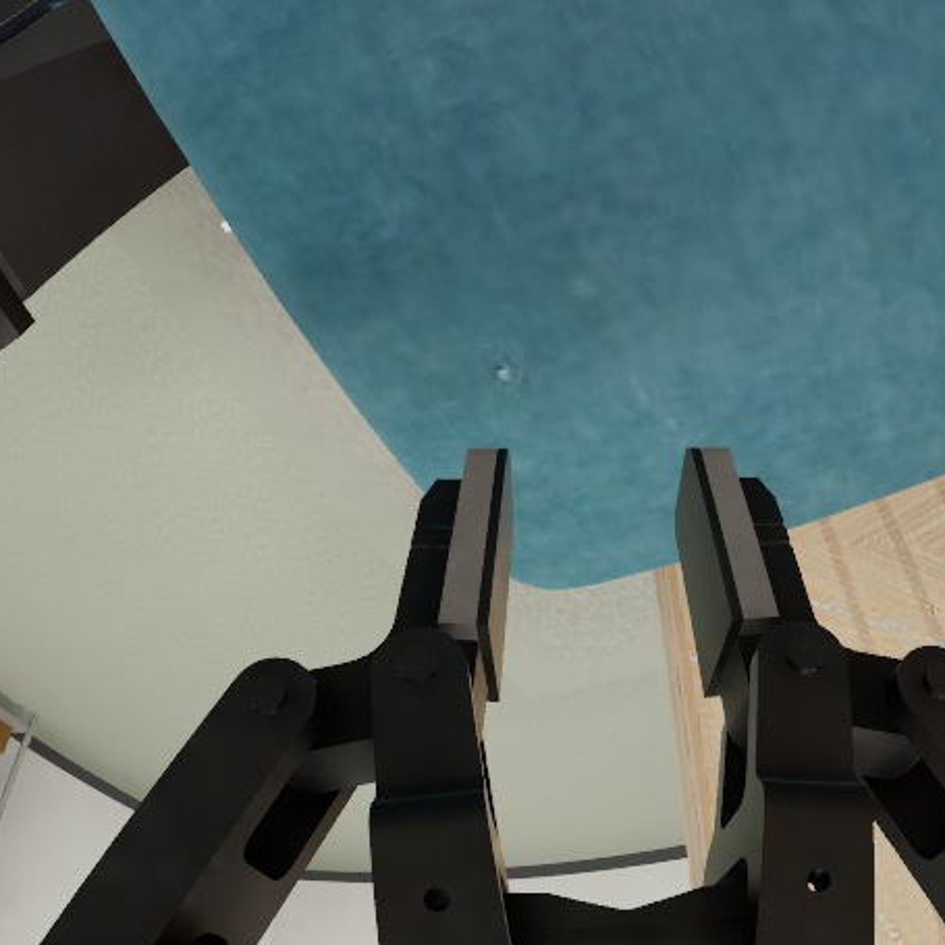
If the end effector travels 40 cm straight along where it's pointed, does it stop short of the spot at pixel (912,356)? Answer: No.
Could you work out how far sideways the hand needs to shift to line up with the spot at pixel (428,478) (centimetres)? Positive means right. Answer: -8.7
distance from camera to the spot at pixel (466,179) (centimetres)? Answer: 29.8
Is the gripper's aim off the spot at pixel (466,179) by no more than 2.4 cm? Answer: No.
By how much should the gripper move forward to bring its tips level with the spot at pixel (428,478) (centimetres)? Answer: 22.1
